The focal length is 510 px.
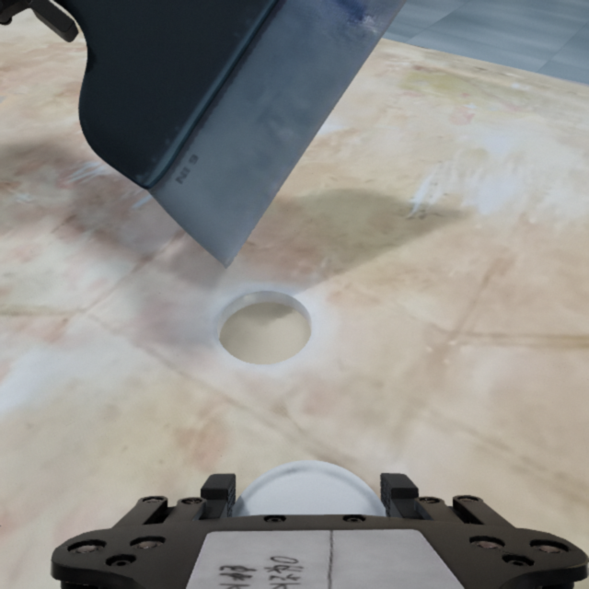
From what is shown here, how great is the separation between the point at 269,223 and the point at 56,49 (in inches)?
14.40

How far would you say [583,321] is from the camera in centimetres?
27.7

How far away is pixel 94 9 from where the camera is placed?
0.807ft

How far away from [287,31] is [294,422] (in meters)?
0.191

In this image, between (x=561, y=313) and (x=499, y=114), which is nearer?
(x=561, y=313)

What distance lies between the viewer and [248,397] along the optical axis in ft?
0.803

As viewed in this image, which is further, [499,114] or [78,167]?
[499,114]

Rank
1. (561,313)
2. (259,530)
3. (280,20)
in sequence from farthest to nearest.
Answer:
1. (561,313)
2. (280,20)
3. (259,530)

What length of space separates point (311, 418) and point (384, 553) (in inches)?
6.04

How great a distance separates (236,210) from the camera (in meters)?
0.258

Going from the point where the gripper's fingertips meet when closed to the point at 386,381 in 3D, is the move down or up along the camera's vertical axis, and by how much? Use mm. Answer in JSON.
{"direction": "up", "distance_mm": 21}

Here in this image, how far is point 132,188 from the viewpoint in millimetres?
361

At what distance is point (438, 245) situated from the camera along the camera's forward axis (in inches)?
12.57

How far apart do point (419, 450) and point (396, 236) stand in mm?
146

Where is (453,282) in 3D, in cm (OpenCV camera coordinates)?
(9.3, -0.7, 29.7)

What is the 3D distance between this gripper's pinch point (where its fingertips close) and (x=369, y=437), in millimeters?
83

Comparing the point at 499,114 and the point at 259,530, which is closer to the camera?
the point at 259,530

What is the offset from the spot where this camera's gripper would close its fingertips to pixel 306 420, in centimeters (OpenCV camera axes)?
(0.2, -0.5, 8.4)

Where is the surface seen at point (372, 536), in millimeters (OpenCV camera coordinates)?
(14, 44, 93)

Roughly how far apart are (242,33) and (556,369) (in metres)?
0.229

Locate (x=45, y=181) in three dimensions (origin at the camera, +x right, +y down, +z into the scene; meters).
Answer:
(-0.180, -0.082, 0.366)

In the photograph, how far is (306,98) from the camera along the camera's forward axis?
25.5 cm

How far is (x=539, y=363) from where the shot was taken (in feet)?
0.846

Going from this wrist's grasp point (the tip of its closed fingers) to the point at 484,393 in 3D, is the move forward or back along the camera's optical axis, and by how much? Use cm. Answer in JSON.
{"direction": "forward", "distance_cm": 9.4}

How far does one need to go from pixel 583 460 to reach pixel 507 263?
0.125m

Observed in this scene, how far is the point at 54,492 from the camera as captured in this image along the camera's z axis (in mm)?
213

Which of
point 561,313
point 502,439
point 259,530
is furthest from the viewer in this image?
point 561,313
